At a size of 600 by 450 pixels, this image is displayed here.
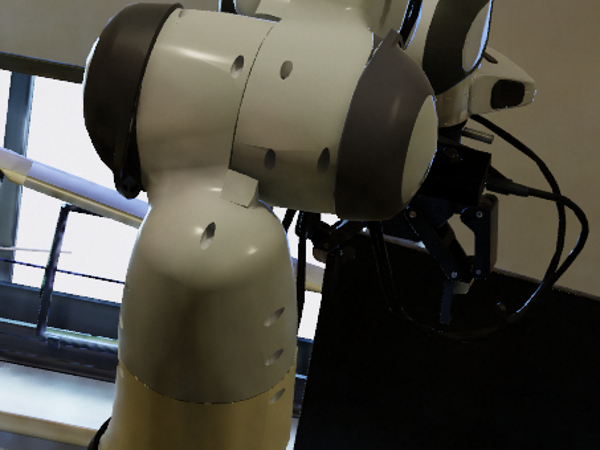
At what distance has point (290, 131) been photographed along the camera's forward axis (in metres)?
2.281

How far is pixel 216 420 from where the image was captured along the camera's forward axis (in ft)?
7.618

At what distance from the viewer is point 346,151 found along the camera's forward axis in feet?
7.468

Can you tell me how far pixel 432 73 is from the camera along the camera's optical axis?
8.782 feet

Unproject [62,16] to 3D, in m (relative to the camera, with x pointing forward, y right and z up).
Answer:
(3.633, -0.224, 0.197)

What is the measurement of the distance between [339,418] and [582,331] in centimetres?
23.4

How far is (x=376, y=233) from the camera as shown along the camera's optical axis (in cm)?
270.2

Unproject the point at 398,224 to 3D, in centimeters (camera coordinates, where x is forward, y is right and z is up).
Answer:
(286.7, 7.3, 0.0)

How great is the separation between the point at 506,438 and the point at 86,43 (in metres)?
0.685

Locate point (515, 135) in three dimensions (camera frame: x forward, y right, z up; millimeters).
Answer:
(3517, 198, 82)

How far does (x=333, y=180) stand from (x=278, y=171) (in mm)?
33

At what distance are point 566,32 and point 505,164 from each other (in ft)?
0.455

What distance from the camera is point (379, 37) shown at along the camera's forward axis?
2.332m

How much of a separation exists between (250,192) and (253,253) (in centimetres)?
4.2

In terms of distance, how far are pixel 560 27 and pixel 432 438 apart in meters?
0.466

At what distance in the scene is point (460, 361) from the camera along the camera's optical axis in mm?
3185

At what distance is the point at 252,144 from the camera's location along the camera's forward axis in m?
2.287

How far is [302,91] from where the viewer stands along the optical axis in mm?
2283
